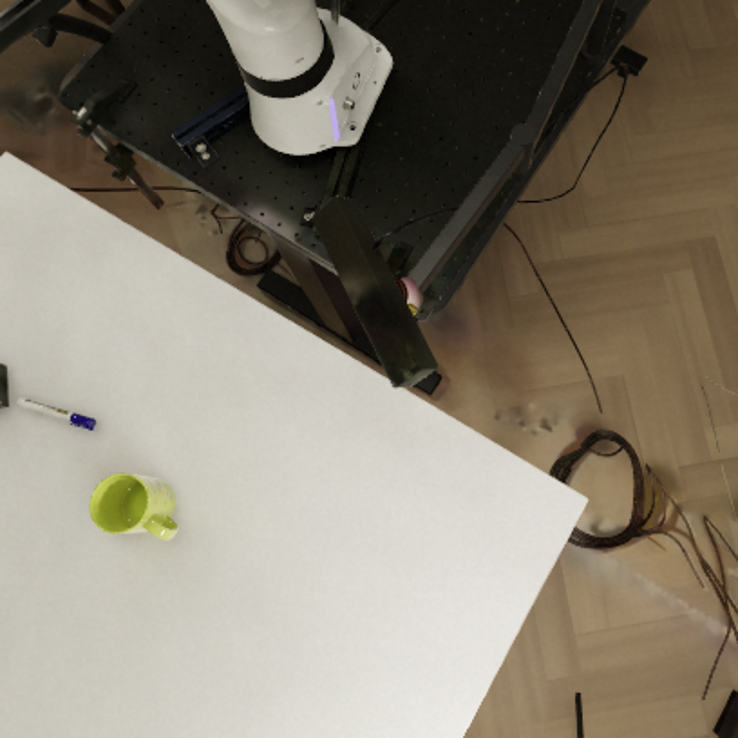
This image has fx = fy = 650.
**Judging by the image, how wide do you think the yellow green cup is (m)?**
0.08

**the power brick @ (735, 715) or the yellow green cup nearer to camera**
yellow green cup

